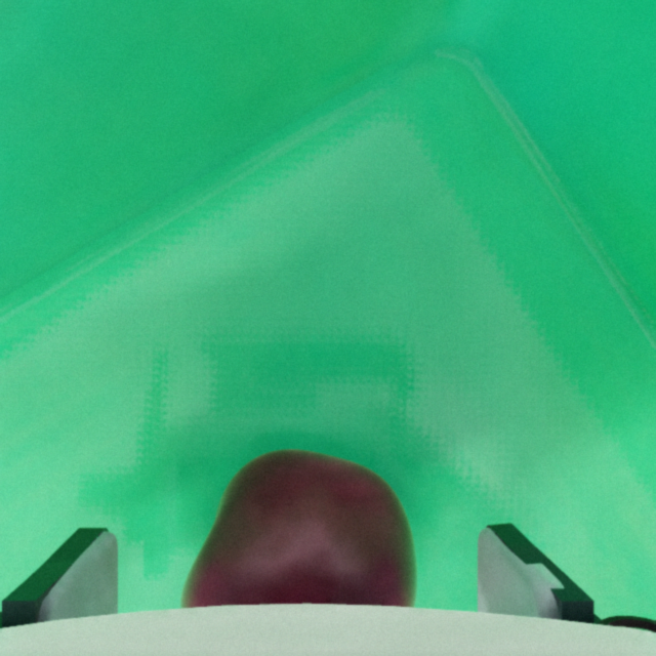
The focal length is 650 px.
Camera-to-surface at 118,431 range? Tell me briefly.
It's about 0.174 metres away.
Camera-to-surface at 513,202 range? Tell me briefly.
It's about 0.187 metres away.
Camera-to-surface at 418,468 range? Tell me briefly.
It's about 0.180 metres away.
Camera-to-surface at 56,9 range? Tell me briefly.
It's about 0.101 metres away.
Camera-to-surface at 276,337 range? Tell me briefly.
It's about 0.179 metres away.
